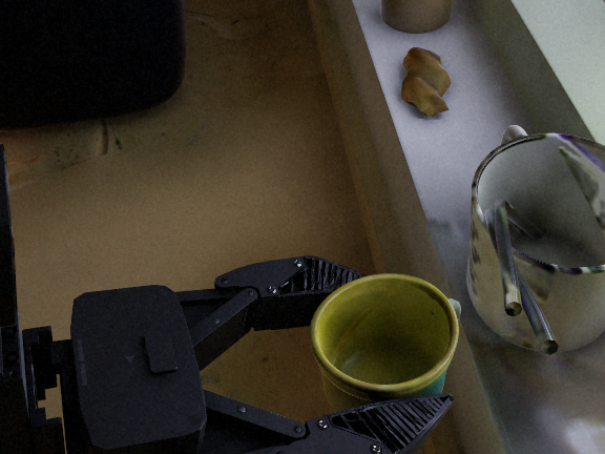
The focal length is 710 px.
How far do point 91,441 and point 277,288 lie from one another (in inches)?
4.85

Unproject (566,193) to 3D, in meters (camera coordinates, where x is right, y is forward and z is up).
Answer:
(0.160, 0.432, 0.020)

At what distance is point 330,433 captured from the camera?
300mm

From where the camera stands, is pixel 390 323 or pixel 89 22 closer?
pixel 390 323

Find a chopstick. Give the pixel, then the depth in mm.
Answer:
(540, 318), 234 mm

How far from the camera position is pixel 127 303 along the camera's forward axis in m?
0.315

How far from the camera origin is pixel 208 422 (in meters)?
0.304

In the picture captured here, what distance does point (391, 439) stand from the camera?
0.997 feet

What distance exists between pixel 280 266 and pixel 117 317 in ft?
0.307

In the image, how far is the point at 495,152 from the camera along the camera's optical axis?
1.311 ft

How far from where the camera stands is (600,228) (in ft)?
1.403

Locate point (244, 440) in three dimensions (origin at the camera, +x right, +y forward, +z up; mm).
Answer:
(-25, 300, -90)

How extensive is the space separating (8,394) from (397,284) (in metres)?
0.190

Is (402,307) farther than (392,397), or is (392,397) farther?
(402,307)

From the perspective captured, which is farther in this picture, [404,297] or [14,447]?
[404,297]

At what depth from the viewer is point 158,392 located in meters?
0.284

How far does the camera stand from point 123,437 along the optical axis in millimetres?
267
